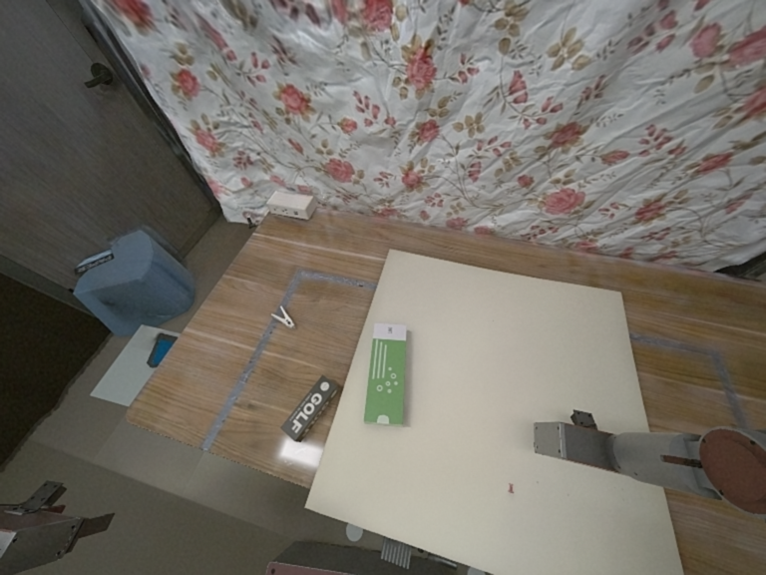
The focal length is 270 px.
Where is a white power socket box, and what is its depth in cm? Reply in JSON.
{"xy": [299, 209], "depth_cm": 85.6}
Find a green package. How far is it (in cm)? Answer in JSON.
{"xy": [383, 384], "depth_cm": 54.1}
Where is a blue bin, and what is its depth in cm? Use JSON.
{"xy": [120, 289], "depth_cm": 139.9}
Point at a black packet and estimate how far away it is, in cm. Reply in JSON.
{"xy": [323, 393], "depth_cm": 55.9}
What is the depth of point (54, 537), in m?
0.350
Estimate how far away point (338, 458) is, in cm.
52.0
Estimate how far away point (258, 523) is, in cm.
115.0
